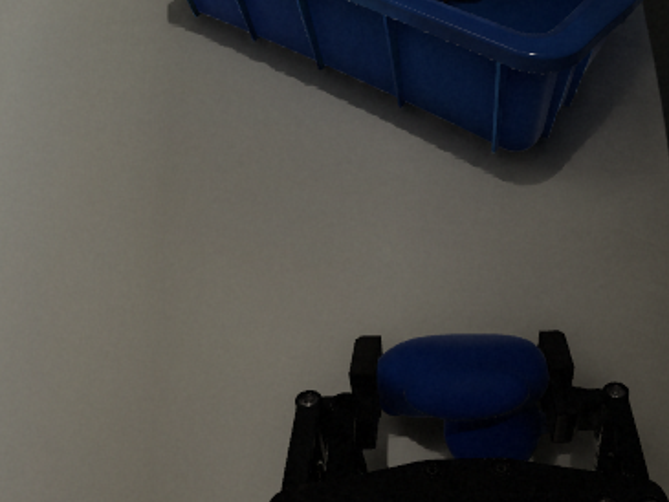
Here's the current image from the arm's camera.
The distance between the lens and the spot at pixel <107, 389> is 21.7 cm.
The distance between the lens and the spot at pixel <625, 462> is 11.9 cm.
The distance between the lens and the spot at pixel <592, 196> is 21.9 cm.
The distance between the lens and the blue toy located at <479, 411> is 14.1 cm.
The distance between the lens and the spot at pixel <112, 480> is 19.9 cm.
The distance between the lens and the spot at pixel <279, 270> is 22.8 cm.
